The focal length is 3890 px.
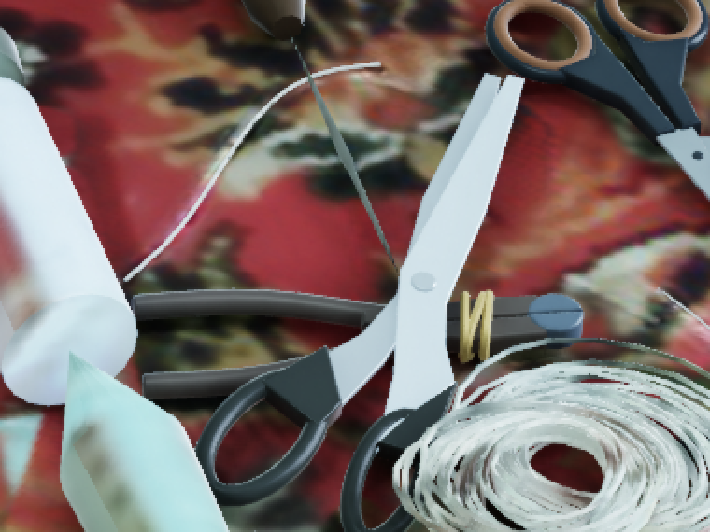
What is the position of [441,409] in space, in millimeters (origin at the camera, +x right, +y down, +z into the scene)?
(19, 31, 847)

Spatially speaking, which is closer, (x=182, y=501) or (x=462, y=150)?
(x=182, y=501)

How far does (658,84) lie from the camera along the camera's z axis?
941 millimetres

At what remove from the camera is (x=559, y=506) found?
2.718ft

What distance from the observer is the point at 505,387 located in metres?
0.855

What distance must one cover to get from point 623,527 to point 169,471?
95mm

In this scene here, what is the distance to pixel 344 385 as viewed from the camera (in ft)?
2.798

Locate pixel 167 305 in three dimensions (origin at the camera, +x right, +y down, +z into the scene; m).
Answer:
(-0.042, 0.009, 0.876)

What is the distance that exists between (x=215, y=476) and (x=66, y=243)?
0.063 meters

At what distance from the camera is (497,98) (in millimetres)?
916

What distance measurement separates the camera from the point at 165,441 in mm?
810

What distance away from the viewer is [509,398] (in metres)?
0.855

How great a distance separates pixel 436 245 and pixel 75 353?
8.9cm

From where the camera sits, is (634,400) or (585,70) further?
(585,70)

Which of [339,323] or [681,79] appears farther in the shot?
[681,79]

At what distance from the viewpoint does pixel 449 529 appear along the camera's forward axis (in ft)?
2.655

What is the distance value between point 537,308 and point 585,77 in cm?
8.7
